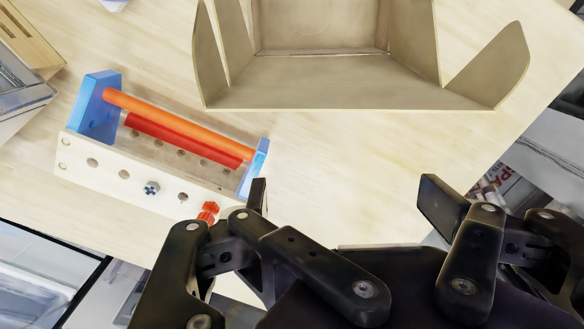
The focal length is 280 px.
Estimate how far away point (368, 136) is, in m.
0.47
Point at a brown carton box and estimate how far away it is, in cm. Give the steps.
Position in the image: (484, 85)
Opposite edges: (192, 55), (530, 57)
Apparent size = √((530 − 192)² + (57 − 55)²) = 338 px
True size ≈ 20.7 cm
Depth = focal length × true size / apparent size = 280 × 20.7 / 338 = 17.1 cm
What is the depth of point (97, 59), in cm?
42.3
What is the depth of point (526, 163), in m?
0.99
